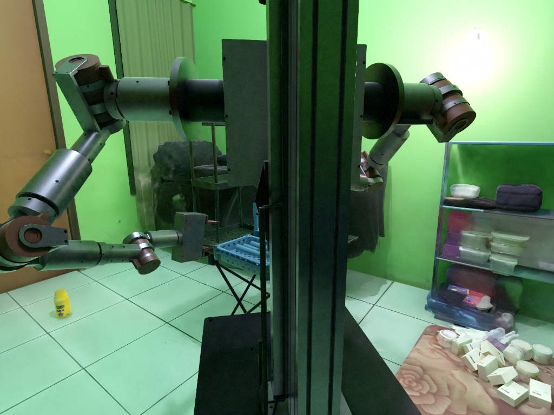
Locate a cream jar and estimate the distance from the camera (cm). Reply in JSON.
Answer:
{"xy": [539, 352], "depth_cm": 127.9}

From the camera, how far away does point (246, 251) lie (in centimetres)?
117.5

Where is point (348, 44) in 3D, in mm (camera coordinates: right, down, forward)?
(96, -222, 422)

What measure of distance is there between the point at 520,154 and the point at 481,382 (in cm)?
107.8

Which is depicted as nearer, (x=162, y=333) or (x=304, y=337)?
(x=304, y=337)

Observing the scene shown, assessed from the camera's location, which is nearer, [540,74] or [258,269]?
[258,269]

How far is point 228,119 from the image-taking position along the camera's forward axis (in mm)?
606

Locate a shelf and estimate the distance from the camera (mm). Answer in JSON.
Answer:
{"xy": [539, 275], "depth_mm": 1452}

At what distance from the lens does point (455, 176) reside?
1717mm

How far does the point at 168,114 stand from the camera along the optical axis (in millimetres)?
662

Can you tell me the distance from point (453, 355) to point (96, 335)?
1645 millimetres

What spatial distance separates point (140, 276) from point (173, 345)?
33.63 inches

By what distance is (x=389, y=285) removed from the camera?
78.48 inches

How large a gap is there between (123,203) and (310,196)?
2.30m

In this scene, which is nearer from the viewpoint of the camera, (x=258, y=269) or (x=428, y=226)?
(x=258, y=269)

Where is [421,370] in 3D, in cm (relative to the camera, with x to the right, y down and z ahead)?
(57.9, 65.7, 125.0)

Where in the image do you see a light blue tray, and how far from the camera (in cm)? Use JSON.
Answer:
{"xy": [251, 238], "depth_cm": 126.6}

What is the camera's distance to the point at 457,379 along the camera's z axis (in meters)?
1.21

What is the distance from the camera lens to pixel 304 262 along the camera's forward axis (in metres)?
0.48

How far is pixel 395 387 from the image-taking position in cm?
71.5
